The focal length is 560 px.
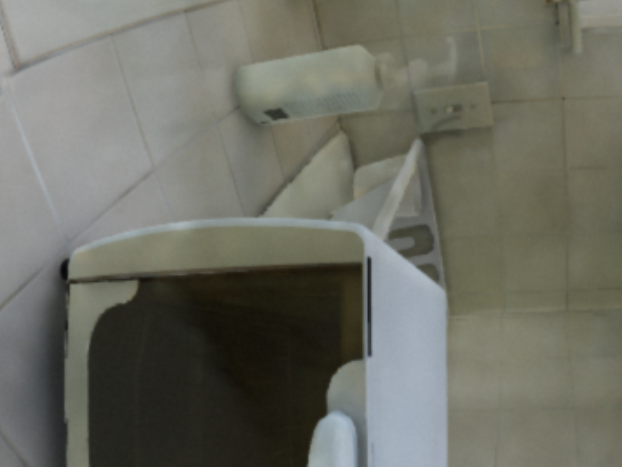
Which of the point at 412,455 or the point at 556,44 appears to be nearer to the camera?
the point at 412,455

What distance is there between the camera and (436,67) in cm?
77.5

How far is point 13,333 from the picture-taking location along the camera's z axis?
285 millimetres

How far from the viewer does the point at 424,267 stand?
3.089ft

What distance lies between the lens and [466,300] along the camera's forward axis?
94.7 centimetres

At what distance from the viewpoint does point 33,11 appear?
30.8 cm

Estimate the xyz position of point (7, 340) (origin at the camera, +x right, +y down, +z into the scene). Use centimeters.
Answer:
(-17.3, 5.5, 28.1)

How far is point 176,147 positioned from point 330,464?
32.5 centimetres

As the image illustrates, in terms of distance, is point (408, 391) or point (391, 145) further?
point (391, 145)

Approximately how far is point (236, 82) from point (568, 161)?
1.682ft

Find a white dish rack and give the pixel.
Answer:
(408, 204)

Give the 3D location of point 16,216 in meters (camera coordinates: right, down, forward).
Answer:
(-0.172, -0.014, 0.297)

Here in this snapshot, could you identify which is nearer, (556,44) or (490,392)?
(556,44)

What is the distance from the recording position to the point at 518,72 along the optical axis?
0.74m

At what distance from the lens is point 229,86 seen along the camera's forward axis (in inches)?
21.44

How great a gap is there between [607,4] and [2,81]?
2.313 ft

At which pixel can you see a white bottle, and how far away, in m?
(311, 81), 0.521 m

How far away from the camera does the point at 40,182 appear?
1.040ft

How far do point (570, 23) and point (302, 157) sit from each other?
407mm
